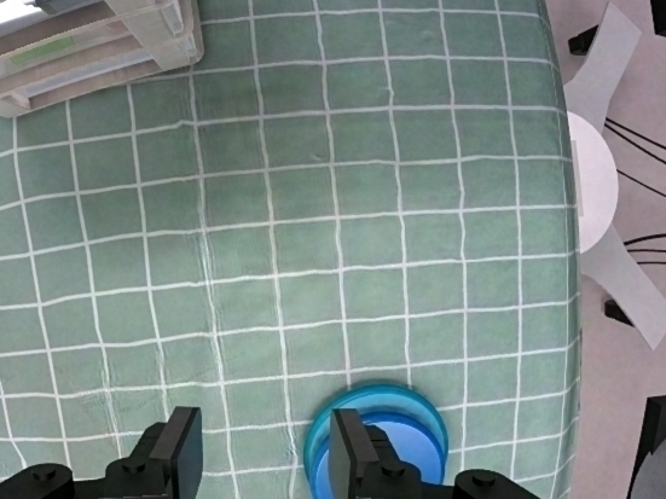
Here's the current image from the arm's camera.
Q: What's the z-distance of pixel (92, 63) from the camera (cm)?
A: ~31.3 cm
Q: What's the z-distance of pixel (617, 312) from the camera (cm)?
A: ~115.4 cm
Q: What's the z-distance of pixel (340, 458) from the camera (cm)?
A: ~12.8 cm
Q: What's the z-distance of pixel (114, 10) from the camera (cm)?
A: ~24.6 cm
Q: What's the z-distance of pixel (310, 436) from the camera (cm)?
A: ~40.0 cm
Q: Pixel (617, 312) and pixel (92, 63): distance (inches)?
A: ~46.8 in
